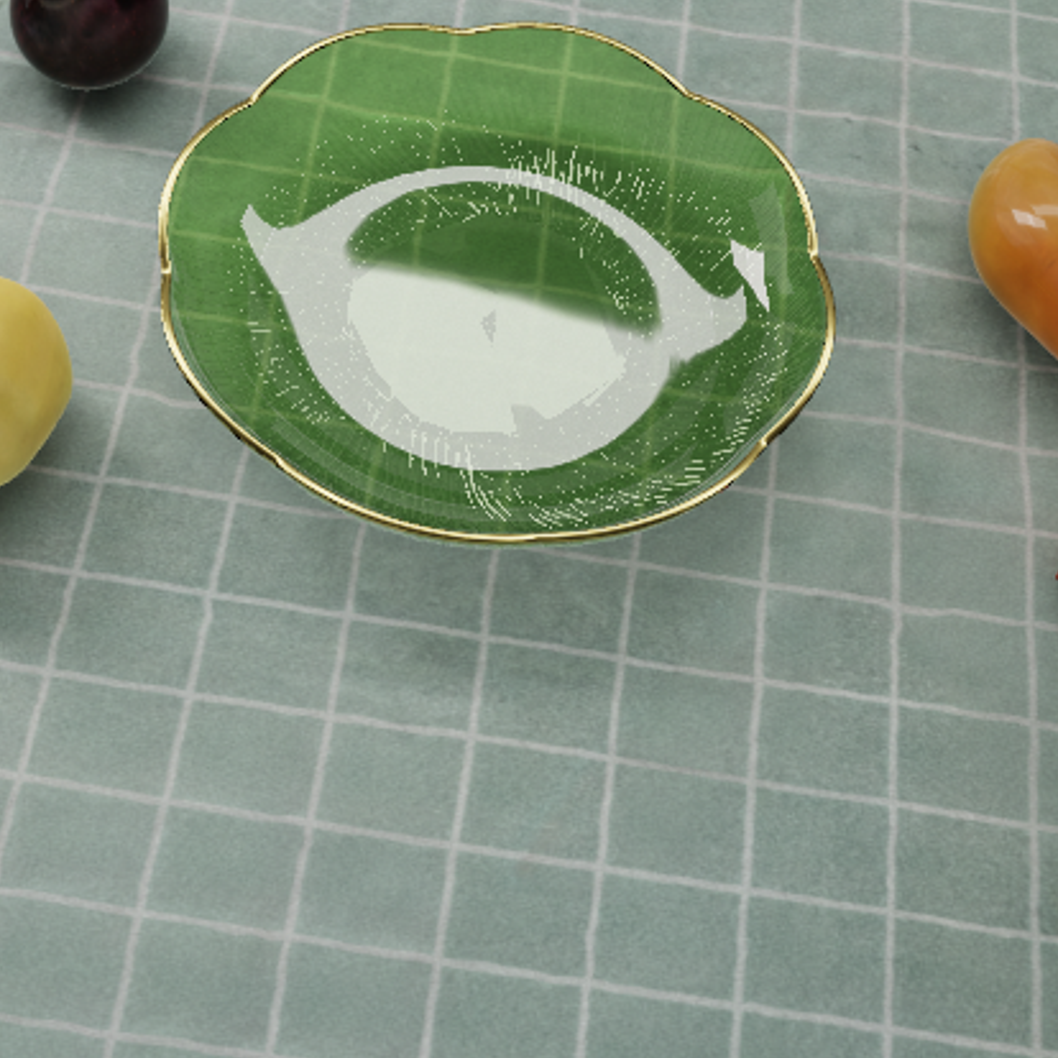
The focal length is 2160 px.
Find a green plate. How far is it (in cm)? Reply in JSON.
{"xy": [652, 256], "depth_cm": 84.0}
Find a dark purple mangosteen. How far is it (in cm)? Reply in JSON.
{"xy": [106, 14], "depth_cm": 83.5}
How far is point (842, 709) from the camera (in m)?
0.74
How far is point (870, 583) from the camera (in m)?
0.77
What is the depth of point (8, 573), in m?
0.74
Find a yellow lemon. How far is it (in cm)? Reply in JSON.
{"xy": [1, 387], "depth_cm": 71.4}
